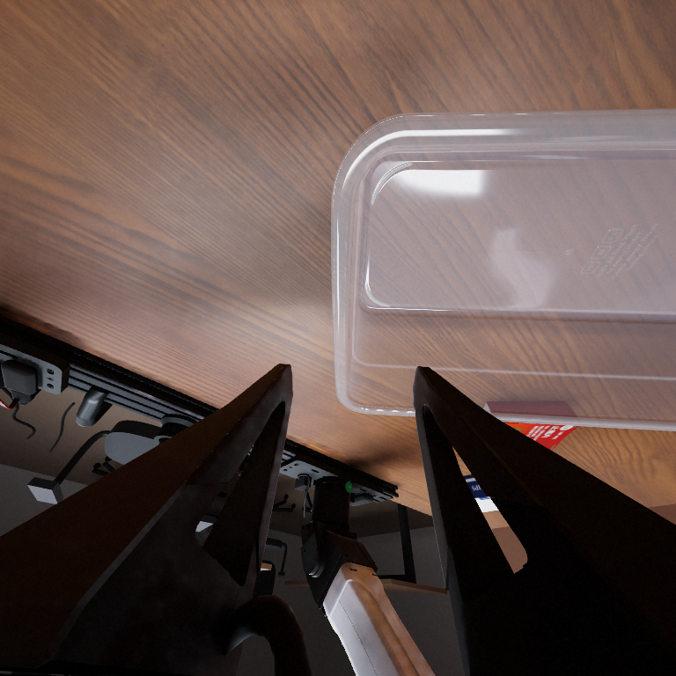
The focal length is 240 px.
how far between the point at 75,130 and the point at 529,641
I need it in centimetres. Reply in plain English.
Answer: The real-world distance between the point at 75,130 and the point at 529,641 is approximately 27.6cm.
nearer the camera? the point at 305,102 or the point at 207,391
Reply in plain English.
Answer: The nearer to the camera, of the point at 305,102 and the point at 207,391, is the point at 305,102.
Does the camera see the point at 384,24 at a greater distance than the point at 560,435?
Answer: no
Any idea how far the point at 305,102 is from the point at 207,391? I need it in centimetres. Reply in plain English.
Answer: In the real scene, the point at 305,102 and the point at 207,391 are separated by 30.9cm, point to point.
